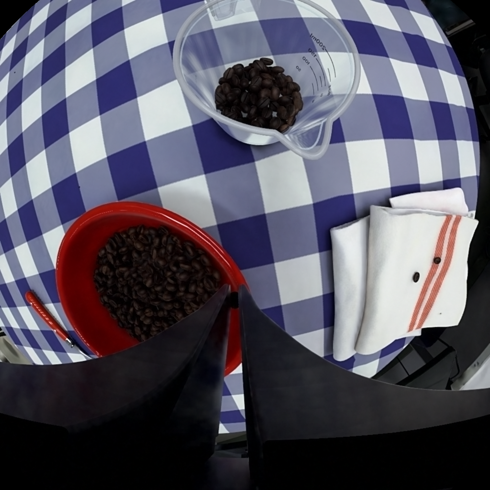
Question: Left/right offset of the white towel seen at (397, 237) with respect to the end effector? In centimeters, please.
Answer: 11.7 cm to the right

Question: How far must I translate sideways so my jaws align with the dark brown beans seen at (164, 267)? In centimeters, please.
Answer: 5.8 cm to the left

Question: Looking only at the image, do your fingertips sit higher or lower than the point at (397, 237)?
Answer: lower

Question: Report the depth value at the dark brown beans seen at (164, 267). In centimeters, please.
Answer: 16.7 cm

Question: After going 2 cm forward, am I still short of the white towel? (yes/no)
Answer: yes

